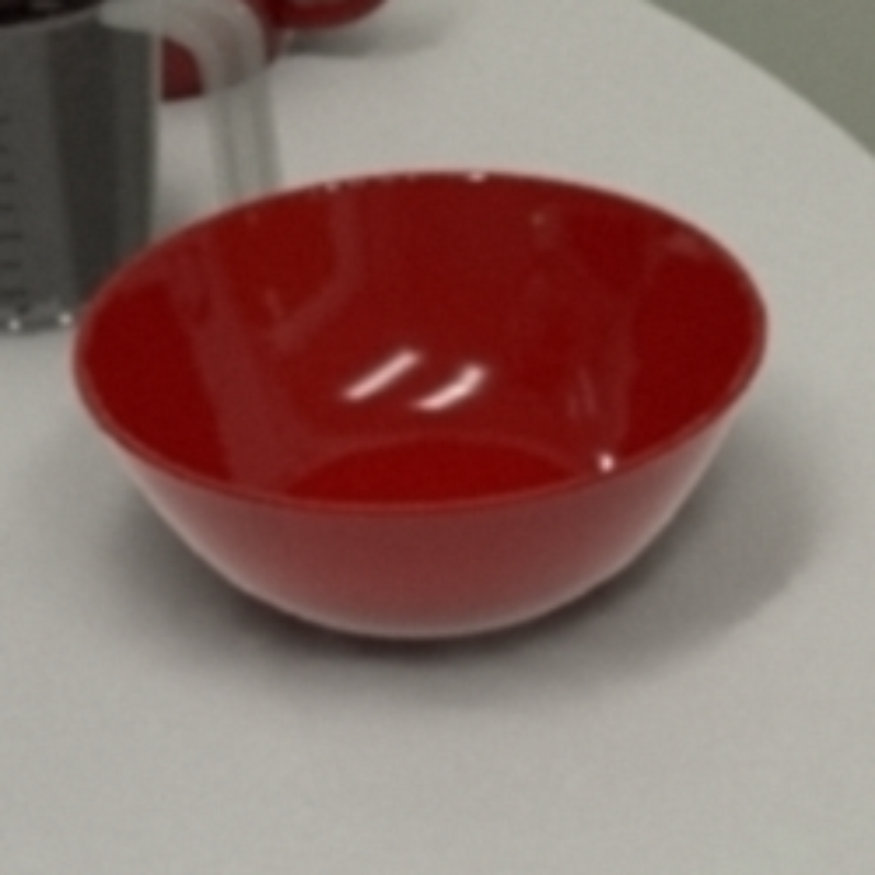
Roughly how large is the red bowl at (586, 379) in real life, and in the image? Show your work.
Actual size ≈ 15.2 cm
Edge pixels: (84, 404), (742, 404)
Size in the image = 742 - 84 = 658 px
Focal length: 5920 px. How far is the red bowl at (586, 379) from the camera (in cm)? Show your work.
Depth = focal length · actual size / size in the image = 5920 · 15.2 / 658 = 136.8 cm
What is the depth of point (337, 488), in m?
1.406
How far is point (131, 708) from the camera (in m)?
1.339
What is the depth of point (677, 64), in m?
1.601
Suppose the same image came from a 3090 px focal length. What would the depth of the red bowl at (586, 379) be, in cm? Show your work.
Depth = focal length · actual size / size in the image = 3090 · 15.2 / 658 = 71.4 cm
